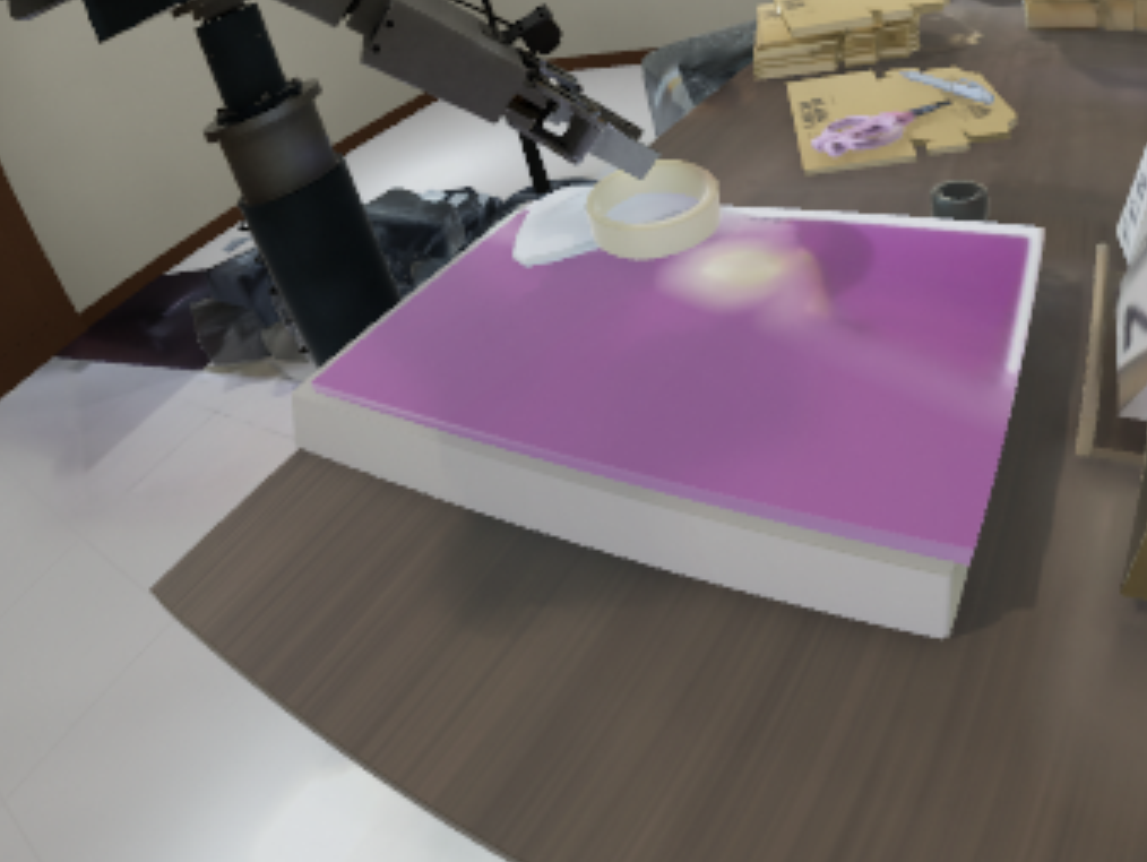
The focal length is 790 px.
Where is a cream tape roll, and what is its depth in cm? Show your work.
Location: (629, 235)
Edge pixels: (590, 226), (718, 193)
Size in pixels = √((718 - 590)² + (226 - 193)²) = 132 px
Physical size ≈ 8.8 cm
Distance from the camera = focal length × physical size / size in pixels = 790 × 8.8 / 132 = 52.7 cm
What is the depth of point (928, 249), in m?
0.440
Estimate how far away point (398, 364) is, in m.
0.482
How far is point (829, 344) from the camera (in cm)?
38.9
